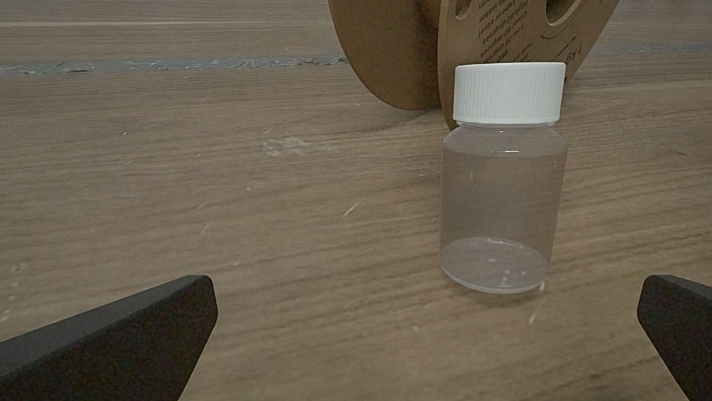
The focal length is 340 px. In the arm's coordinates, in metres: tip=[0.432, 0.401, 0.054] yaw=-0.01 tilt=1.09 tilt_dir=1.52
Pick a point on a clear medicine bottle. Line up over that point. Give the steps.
Clear medicine bottle: at (483, 189)
Where the gripper would land: (403, 395)
Offset right in the picture ~ 0.024 m
Offset up in the picture ~ 0.048 m
Picture right, in the arm's axes = (cos(yaw), sin(yaw)) = (cos(-0.01), sin(-0.01)) = (1.000, -0.010)
Picture up, in the arm's axes = (-sin(yaw), cos(yaw)) = (0.010, 1.000)
Move = offset right * picture right + offset up * picture up = 0.024 * (1.000, -0.010) + 0.048 * (0.010, 1.000) = (0.024, 0.048) m
Goal = tip + move = (0.432, 0.401) + (0.024, 0.048) = (0.456, 0.449) m
Distance to move = sqrt(0.024**2 + 0.048**2) = 0.054 m
Lined up before moving (within 0.02 m)? 0.054 >= 0.02, so no
